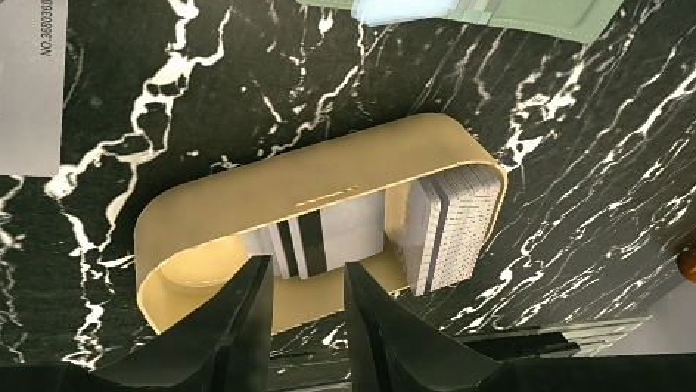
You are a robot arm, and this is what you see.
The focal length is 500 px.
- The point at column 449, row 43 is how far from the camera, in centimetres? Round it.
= 24
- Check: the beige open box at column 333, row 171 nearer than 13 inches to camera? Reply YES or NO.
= YES
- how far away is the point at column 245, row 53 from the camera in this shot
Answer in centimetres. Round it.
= 20
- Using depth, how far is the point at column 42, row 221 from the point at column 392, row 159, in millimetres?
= 165
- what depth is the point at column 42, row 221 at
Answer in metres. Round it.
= 0.22
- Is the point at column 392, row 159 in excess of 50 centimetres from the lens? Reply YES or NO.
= NO
